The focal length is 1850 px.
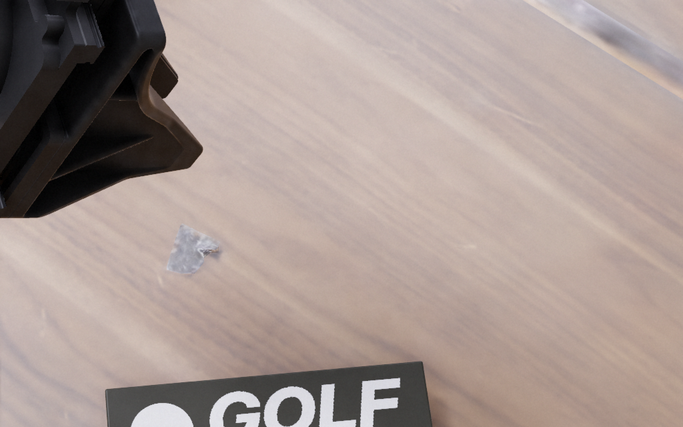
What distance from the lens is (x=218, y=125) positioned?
2.762 ft

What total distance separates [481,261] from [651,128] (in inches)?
4.28

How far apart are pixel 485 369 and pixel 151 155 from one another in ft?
0.717

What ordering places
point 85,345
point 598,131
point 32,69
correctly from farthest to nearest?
point 598,131 > point 85,345 > point 32,69

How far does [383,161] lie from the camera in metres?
0.839

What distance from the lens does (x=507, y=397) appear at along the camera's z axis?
2.595 feet

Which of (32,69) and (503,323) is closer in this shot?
(32,69)

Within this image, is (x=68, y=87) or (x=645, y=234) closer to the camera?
(x=68, y=87)

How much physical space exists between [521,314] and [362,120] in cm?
11.8

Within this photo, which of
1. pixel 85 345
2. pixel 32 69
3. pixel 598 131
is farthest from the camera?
pixel 598 131

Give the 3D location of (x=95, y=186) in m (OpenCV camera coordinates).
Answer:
(-0.084, -0.009, 0.633)

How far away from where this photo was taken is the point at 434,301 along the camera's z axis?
809mm

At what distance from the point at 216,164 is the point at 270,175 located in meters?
0.025

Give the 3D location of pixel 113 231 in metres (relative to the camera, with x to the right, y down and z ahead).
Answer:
(-0.100, 0.008, 0.814)

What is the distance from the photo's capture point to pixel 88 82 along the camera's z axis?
0.567 metres

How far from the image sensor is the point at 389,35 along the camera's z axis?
2.855 feet

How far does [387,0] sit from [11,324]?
0.780 ft

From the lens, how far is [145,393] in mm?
734

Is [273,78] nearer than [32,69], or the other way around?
[32,69]

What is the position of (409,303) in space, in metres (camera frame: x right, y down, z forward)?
(0.030, 0.039, 0.808)

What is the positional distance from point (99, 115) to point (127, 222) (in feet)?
0.708

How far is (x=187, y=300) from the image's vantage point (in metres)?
0.801

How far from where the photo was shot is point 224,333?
79.5 centimetres
